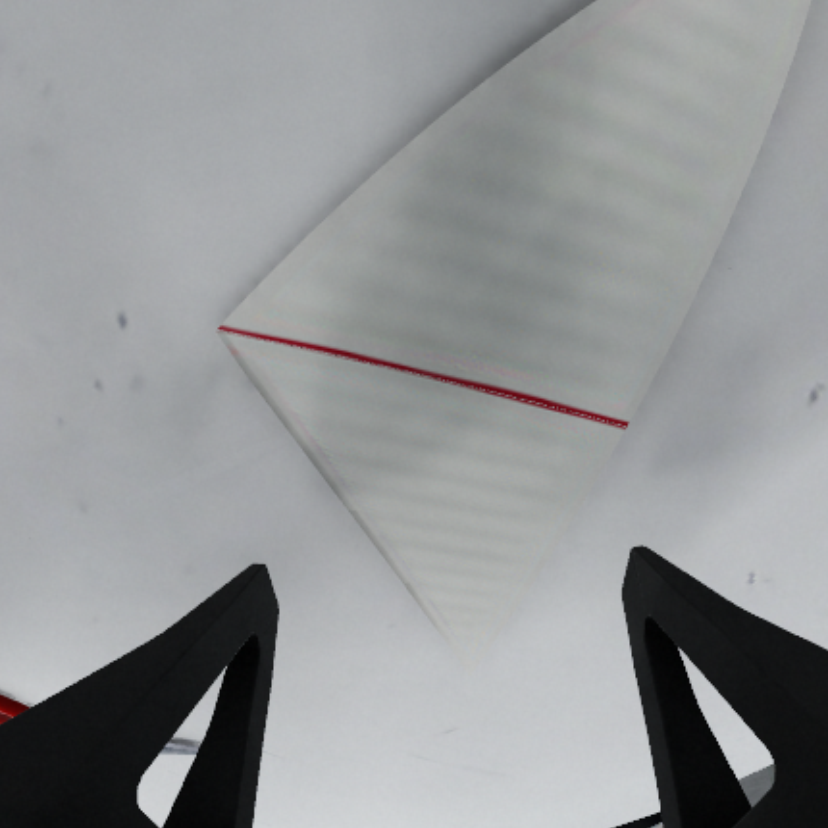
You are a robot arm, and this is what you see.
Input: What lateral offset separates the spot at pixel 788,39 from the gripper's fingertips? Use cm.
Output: For the spot at pixel 788,39: 5.8 centimetres right.
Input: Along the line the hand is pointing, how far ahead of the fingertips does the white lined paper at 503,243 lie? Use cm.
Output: About 1.6 centimetres along the axis.
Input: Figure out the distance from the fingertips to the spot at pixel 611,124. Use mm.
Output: About 92 millimetres straight-line.
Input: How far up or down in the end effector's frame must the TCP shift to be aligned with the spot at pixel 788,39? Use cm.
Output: Move 10.9 centimetres up.
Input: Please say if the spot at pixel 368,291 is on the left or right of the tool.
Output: Left, no doubt.
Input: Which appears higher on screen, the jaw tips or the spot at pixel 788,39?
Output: In the shot, the spot at pixel 788,39 appears higher than the jaw tips.
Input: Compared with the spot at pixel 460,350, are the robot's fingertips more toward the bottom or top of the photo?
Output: The robot's fingertips are nearer the bottom of the photo than the spot at pixel 460,350.
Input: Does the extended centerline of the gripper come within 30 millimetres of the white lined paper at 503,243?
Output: nope
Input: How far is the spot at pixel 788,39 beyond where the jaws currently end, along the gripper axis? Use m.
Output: Estimated 0.010 metres.
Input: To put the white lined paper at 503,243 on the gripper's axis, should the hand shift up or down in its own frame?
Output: Go up.
